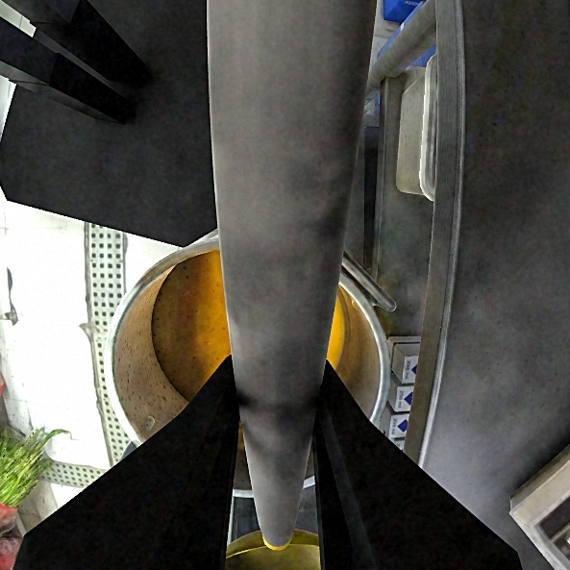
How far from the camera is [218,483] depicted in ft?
0.294

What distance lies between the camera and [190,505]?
55 millimetres

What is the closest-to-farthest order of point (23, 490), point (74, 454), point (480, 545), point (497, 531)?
point (480, 545) < point (497, 531) < point (23, 490) < point (74, 454)

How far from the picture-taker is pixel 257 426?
0.307ft

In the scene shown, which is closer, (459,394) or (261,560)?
(459,394)

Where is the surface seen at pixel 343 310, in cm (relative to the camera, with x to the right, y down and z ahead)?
(10.2, 4.6, 69.5)

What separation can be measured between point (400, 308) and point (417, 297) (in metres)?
0.032

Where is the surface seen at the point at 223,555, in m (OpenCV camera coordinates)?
(-0.016, 0.067, 0.083)

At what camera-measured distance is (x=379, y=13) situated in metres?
0.976

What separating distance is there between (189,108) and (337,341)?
57.3cm

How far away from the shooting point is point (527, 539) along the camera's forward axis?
0.301 m

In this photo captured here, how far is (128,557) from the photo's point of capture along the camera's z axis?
3.9 cm

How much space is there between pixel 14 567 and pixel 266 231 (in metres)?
0.057

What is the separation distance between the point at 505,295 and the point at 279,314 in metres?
0.230

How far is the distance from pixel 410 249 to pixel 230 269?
55.1 cm

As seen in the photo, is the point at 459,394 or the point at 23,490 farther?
the point at 23,490

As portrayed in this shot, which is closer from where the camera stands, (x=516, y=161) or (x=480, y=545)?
(x=480, y=545)

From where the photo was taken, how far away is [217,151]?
5.2 cm

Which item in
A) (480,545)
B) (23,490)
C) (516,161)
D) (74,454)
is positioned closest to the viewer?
(480,545)

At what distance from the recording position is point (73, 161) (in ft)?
2.622

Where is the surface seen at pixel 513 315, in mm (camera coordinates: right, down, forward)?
(157, 22, 245)

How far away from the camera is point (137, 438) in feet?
1.686

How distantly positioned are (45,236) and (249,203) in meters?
1.254
